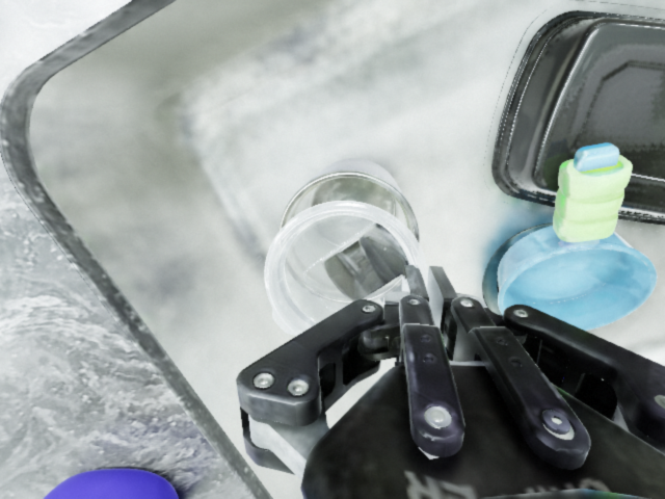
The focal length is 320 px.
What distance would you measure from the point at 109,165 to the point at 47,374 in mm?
130

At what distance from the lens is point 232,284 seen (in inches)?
10.84

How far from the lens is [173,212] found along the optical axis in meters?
0.244

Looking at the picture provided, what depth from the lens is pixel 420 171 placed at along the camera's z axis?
0.891 feet

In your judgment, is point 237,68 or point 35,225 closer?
point 35,225

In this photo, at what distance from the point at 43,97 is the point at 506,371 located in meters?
0.228

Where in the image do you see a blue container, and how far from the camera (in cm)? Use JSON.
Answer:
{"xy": [561, 260], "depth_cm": 27.3}

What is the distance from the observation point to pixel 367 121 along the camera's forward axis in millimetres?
263

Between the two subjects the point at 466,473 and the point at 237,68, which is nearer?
the point at 466,473

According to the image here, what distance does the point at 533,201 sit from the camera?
266 millimetres

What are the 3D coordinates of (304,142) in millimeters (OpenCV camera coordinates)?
(-22, -92, 275)

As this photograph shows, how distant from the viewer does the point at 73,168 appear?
18.8 centimetres

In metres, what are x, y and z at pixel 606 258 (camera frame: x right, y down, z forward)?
(0.242, 0.008, 0.263)

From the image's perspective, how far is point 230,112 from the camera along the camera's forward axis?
0.272 metres

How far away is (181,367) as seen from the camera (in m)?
0.210

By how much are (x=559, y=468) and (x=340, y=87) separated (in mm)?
265

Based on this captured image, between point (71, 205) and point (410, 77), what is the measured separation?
24.2 cm

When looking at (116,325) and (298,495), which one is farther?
(298,495)
